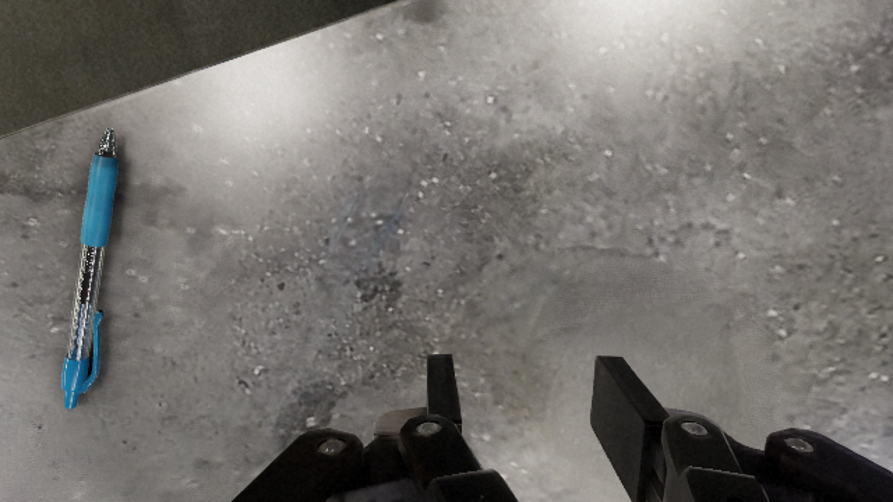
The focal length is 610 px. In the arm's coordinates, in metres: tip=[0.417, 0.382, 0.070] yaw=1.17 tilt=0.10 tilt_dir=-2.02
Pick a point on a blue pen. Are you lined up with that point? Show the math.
Blue pen: at (101, 176)
Where the gripper would land: (503, 273)
Error right in the picture ≈ -0.181 m
Error up in the picture ≈ 0.040 m
Picture right, in the arm's axes = (cos(yaw), sin(yaw)) = (cos(1.17), sin(1.17)) = (0.390, 0.921)
Picture up, in the arm's axes = (-sin(yaw), cos(yaw)) = (-0.921, 0.390)
Move = error right × picture right + error up × picture up = -0.181 × (0.390, 0.921) + 0.040 × (-0.921, 0.390) = (-0.107, -0.151) m
Target = tip + move = (0.417, 0.382) + (-0.107, -0.151) = (0.310, 0.231) m
Distance to move = √((-0.107)² + (-0.151)²) = 0.185 m
Lined up (within 0.02 m)? 0.185 ≥ 0.02, so no
